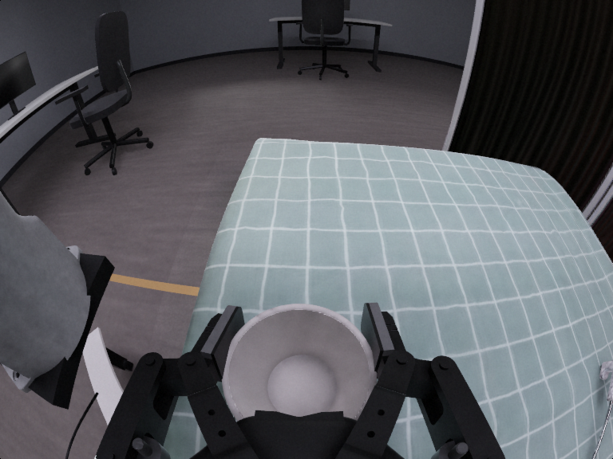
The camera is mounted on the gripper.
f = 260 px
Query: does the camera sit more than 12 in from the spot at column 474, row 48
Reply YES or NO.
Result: YES.
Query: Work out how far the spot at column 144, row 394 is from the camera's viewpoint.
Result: 2.9 in.
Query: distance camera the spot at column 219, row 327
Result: 4.5 in.
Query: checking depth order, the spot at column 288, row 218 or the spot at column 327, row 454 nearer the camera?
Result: The spot at column 327, row 454.
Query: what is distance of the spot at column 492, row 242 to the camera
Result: 10.5 in.
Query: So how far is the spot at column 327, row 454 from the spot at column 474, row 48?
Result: 30.5 in.
